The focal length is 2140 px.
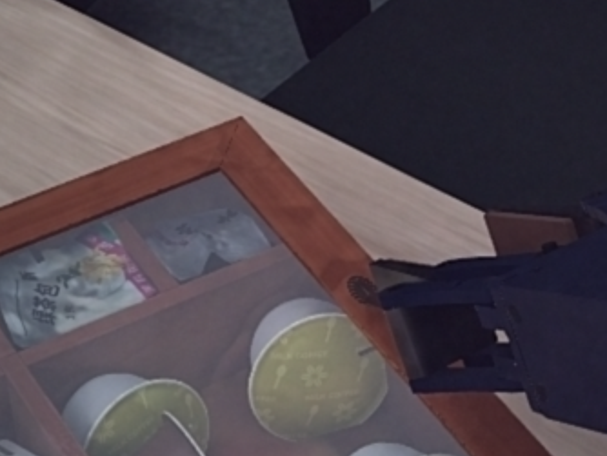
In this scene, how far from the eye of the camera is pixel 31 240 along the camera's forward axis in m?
0.771

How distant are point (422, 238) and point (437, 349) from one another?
0.235 m

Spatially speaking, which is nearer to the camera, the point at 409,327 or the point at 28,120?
the point at 409,327

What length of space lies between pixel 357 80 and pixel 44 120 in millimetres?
298

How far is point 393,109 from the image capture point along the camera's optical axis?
115.7 centimetres

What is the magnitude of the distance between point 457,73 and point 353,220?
33.3 centimetres

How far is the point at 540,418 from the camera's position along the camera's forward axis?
2.557 feet

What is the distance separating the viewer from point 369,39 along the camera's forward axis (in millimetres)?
1205

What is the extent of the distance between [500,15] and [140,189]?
0.475 m

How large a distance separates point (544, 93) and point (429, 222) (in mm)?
322

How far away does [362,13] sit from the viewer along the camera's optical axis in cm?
123.6

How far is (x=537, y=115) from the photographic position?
3.775 ft

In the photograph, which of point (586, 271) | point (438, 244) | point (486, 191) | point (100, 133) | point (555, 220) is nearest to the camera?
point (586, 271)

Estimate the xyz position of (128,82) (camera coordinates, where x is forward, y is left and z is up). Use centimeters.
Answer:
(93.5, 7.6, 6.3)

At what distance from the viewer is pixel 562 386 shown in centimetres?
55.7

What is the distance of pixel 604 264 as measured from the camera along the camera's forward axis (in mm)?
549

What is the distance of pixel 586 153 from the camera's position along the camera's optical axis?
1126mm

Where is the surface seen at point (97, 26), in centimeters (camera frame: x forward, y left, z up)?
(96.6, 9.3, 9.1)

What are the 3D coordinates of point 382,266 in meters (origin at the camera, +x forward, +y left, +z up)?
(0.674, -0.025, -0.012)

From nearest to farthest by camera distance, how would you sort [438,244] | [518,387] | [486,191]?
[518,387] < [438,244] < [486,191]

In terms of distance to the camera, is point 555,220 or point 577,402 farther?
point 555,220

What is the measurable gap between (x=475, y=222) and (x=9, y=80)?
22.1 centimetres

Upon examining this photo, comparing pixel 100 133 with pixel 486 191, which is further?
pixel 486 191
